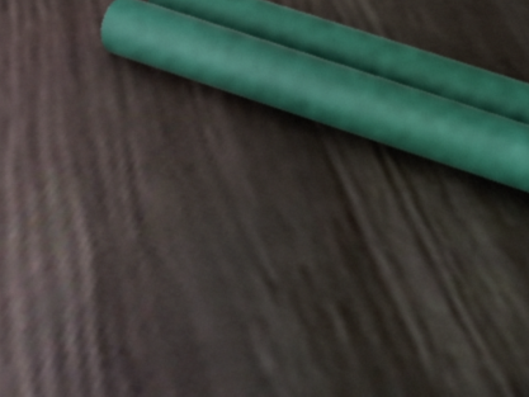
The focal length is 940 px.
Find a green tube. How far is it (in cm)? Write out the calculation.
Pixel: (396, 110)
Opposite edges: (352, 133), (372, 74)
Size in the image = sqrt((372 - 352)**2 + (133 - 74)**2) = 62 px
Real size ~ 1.9 cm
Depth = focal length * real size / size in the image = 940 * 1.9 / 62 = 28.8 cm
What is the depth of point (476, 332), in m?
0.243
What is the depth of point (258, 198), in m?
0.281
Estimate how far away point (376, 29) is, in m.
0.358
